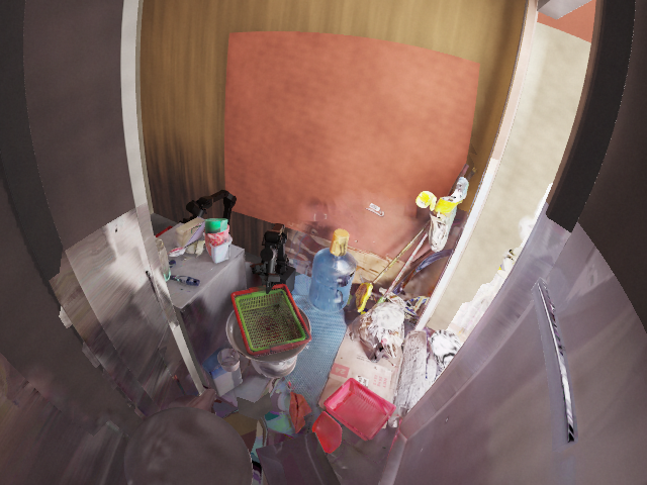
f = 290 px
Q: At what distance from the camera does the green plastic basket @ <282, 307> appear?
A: about 1.32 m
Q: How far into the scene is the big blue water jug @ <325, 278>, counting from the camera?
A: about 1.66 m
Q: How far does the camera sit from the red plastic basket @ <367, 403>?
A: about 1.32 m
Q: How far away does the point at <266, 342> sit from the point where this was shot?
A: about 1.17 m
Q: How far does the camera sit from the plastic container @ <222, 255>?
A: about 1.15 m
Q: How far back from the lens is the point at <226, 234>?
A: about 1.13 m
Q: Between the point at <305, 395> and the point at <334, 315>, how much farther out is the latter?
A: about 0.48 m
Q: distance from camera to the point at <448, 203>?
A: about 1.22 m
